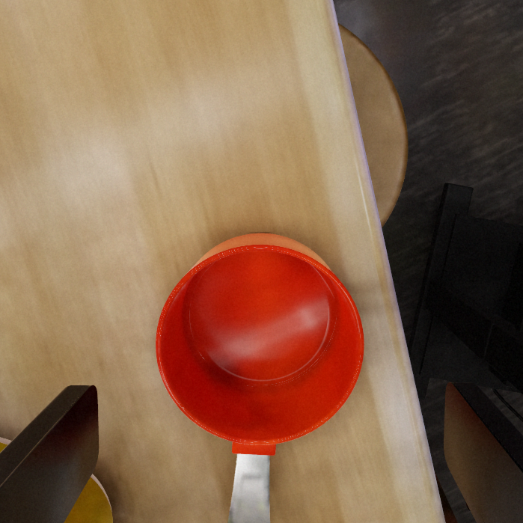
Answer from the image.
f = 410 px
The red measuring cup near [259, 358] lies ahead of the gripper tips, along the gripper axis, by 2.3 inches.
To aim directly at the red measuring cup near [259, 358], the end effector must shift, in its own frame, down.
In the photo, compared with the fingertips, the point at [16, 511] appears lower.
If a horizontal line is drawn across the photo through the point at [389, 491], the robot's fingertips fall above it.
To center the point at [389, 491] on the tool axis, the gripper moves 2.1 inches right and 3.3 inches down.
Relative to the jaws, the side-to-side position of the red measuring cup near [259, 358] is 0.2 inches left.
